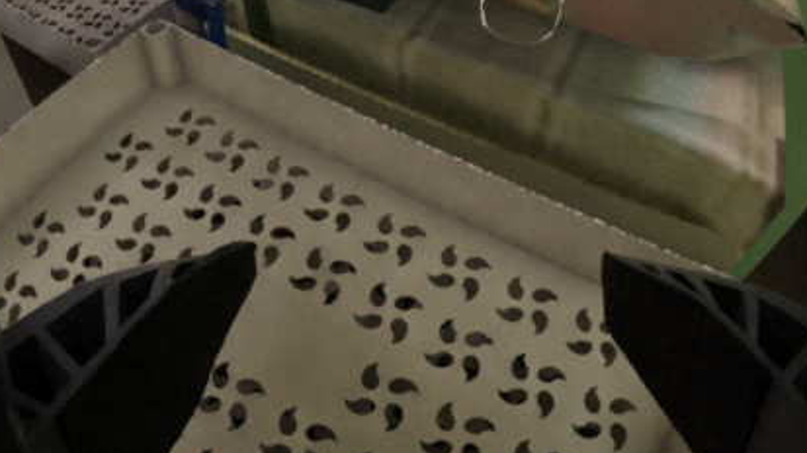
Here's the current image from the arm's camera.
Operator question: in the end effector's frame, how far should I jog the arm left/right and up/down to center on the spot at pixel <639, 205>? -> Right by 109 millimeters; down by 33 millimeters.
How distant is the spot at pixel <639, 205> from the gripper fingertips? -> ~178 millimeters.
